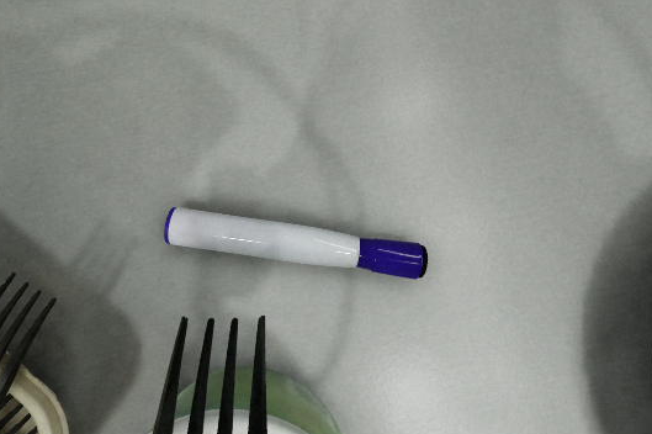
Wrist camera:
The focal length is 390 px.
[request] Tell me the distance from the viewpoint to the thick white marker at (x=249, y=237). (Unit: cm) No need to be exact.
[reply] 19 cm
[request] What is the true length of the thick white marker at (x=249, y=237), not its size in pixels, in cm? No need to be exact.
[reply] 9 cm
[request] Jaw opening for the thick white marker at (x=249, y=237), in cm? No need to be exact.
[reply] 2 cm
